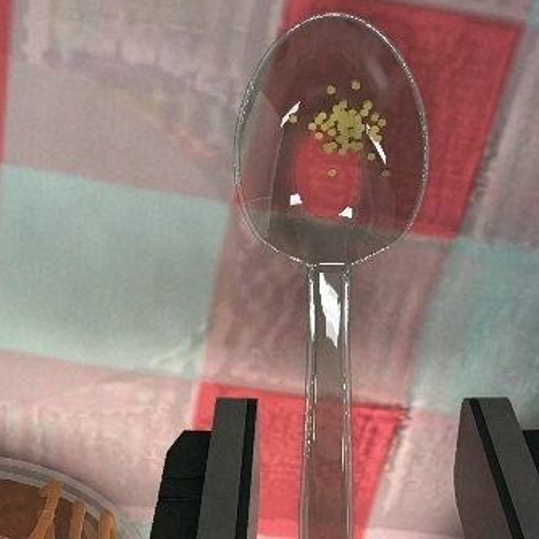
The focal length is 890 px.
remaining stroke from fingertips to the surface at x=342, y=113 (centimeters): 3.1
the surface at x=449, y=265 side relative to gripper (left/right): right
Own-frame vertical TCP shift toward the spoon: up
gripper line-up move for the surface at x=342, y=113 (centimeters): left: 0.3 / up: 4.8
